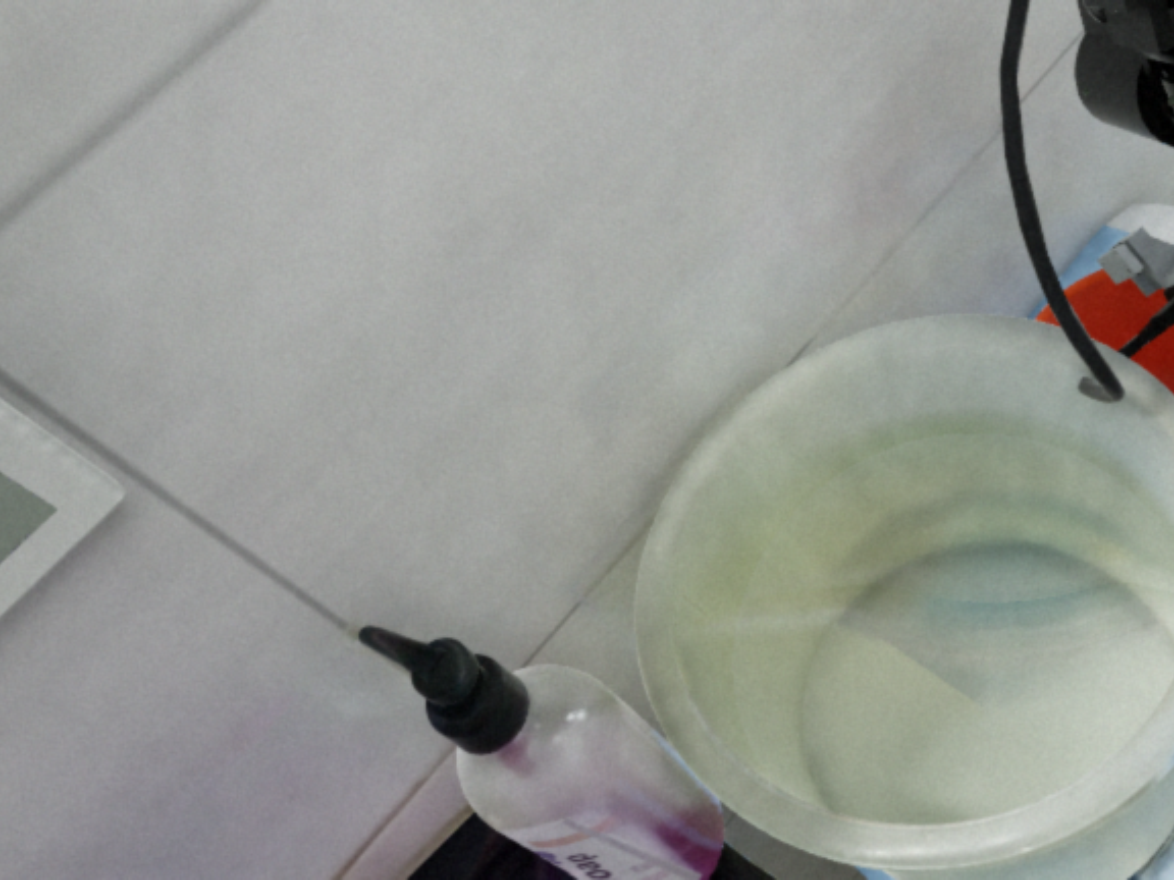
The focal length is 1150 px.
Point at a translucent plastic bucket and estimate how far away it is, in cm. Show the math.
Location: (818, 650)
Edges: (852, 865), (1034, 320)
Apparent span = √((1034 - 852)² + (865 - 320)²) = 575 px
Actual span ≈ 24.2 cm
Depth = focal length · actual span / apparent span = 1150 · 24.2 / 575 = 48.4 cm
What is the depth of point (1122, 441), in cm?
50.4
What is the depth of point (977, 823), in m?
0.41
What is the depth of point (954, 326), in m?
0.52
